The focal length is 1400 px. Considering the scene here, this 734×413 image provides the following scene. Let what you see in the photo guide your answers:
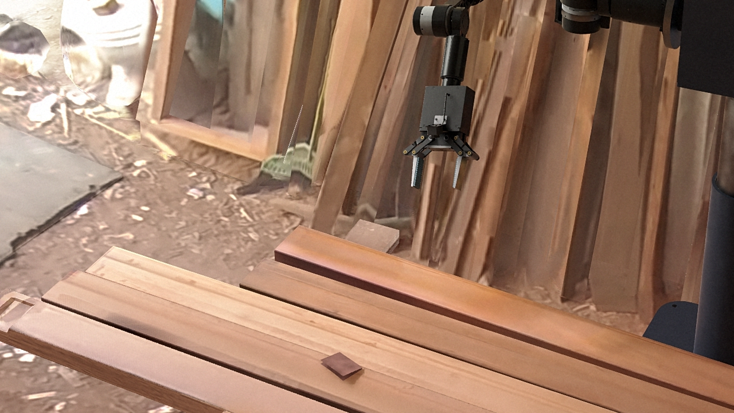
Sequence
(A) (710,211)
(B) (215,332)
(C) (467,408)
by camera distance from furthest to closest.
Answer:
(A) (710,211), (B) (215,332), (C) (467,408)

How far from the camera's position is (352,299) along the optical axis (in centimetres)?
276.4

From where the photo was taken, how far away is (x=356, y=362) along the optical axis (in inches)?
102.90

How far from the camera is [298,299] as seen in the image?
2.768m

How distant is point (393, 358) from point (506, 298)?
28.5 cm

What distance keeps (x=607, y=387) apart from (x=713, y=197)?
65.9cm

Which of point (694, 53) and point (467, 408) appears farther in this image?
point (694, 53)

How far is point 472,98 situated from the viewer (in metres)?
2.779

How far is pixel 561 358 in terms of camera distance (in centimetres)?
261.6

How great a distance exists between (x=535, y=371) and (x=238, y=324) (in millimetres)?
576

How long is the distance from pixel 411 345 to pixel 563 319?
0.995 ft

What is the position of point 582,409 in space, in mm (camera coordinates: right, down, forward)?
(385, 362, 2503)

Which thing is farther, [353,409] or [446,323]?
[446,323]

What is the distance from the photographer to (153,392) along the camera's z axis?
101.95 inches

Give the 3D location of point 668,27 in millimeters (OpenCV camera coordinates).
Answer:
(609, -361, 2828)

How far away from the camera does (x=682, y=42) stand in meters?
2.825

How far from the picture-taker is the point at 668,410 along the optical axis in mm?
2498
